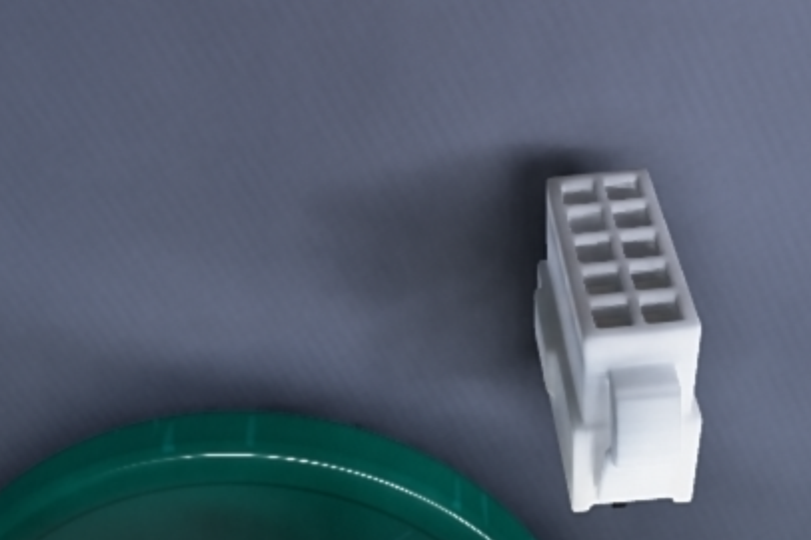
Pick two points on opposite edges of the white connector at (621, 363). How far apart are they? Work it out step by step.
Actual size ≈ 3.2 cm
Opposite edges: (603, 172), (634, 499)
Size in pixels = √((634 - 603)² + (499 - 172)²) = 328 px
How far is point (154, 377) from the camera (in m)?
0.134
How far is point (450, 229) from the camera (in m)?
0.126
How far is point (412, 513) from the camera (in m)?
0.132
